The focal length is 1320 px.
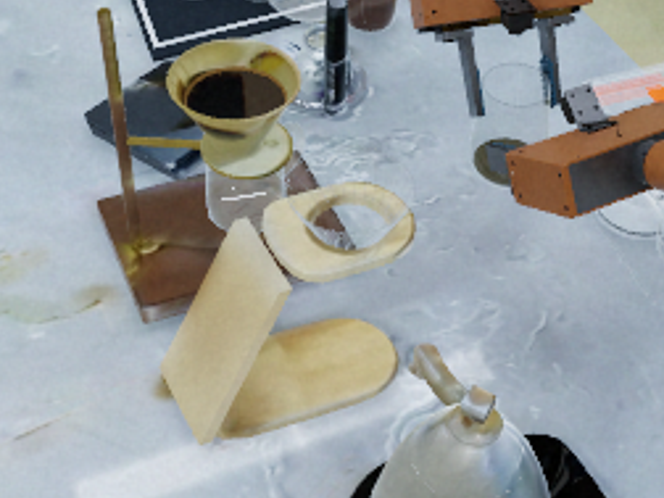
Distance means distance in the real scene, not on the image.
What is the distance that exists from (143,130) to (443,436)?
602mm

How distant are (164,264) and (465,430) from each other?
1.456ft

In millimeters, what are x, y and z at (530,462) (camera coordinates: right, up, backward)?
(148, -160, -972)

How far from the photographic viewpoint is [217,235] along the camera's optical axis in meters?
1.31

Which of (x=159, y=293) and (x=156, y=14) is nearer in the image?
(x=159, y=293)

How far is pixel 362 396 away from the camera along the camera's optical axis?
3.895 feet

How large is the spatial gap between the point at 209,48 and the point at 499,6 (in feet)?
0.85

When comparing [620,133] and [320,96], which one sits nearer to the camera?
[620,133]

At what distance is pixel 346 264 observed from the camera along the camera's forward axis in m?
1.07

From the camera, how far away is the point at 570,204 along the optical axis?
995 millimetres

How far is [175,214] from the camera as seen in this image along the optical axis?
52.55 inches

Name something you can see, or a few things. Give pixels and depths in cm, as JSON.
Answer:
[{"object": "wooden dripper stand", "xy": [220, 386], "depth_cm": 112.4}, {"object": "cream dripper", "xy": [233, 151], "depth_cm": 117.8}, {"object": "brown dripper stand board", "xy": [169, 270], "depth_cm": 128.1}, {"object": "glass dripper", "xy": [338, 185], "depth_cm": 111.9}]

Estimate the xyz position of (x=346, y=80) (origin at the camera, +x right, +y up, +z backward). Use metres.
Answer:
(0.017, 0.189, -1.491)

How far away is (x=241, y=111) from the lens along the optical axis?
3.844 ft

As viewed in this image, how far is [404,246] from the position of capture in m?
1.08

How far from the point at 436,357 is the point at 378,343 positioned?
0.22 meters

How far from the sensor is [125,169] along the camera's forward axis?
4.044 ft
